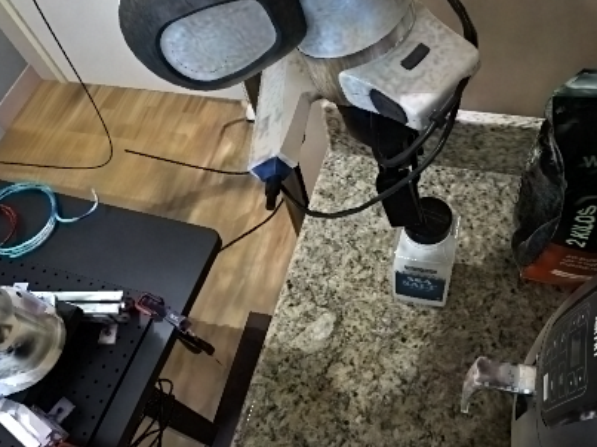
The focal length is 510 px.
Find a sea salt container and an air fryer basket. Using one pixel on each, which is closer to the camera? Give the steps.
Sea salt container: pixel (414, 274), depth ~ 63.0 cm
Air fryer basket: pixel (498, 373), depth ~ 48.8 cm
Comparison: 48.8 < 63.0
Closer to the camera: air fryer basket
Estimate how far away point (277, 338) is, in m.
0.706
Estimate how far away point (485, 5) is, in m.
0.580
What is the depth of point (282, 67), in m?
0.426
